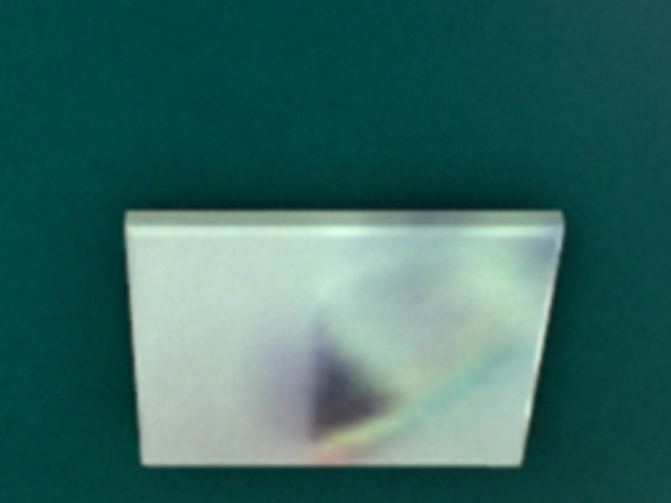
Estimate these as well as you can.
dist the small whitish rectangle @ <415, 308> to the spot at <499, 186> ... 12 mm
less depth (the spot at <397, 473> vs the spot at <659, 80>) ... the spot at <659, 80>
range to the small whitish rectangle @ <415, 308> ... 131 mm
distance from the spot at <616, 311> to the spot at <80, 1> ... 52 mm
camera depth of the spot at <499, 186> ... 128 mm
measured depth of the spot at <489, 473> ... 151 mm
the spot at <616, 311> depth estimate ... 138 mm
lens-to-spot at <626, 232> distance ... 132 mm
